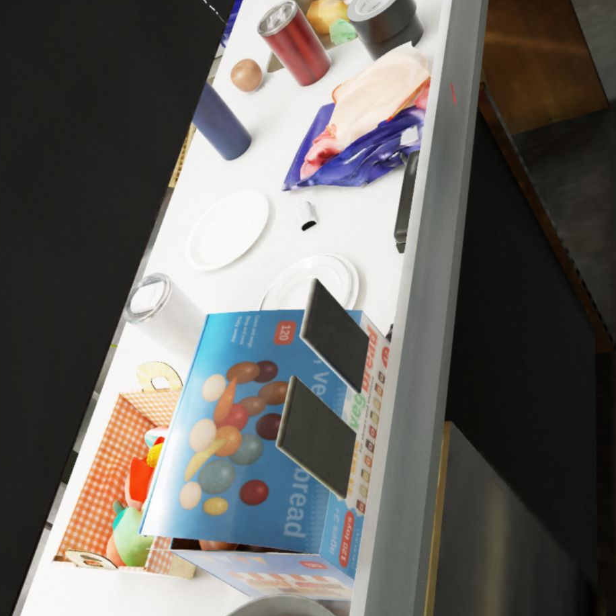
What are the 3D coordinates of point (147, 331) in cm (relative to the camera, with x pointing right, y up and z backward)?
(-23.3, -3.4, -112.4)

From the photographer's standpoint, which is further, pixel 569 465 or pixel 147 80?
pixel 569 465

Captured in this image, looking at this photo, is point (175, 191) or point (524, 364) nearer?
point (524, 364)

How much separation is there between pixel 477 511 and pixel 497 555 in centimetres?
8.1

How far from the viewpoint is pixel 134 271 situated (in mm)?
548

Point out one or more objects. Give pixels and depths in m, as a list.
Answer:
- white plate [242, 228]: 1.384 m
- peach cloth [375, 106]: 1.272 m
- white tumbler [174, 336]: 1.136 m
- dark grey tape rolls [386, 12]: 1.352 m

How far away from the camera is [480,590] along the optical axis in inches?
38.26

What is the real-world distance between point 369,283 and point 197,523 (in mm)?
482

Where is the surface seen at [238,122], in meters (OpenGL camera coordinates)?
(-0.133, 0.355, -1.503)

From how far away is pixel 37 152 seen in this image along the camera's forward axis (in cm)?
49.1

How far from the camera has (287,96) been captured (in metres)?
1.558

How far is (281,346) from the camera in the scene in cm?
88.2

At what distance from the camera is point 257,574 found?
0.849 meters

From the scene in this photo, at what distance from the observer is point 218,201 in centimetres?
144.8

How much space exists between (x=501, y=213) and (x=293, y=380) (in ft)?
2.501

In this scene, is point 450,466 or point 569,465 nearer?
point 450,466

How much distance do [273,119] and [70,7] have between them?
1.018 metres

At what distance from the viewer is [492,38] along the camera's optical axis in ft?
7.139
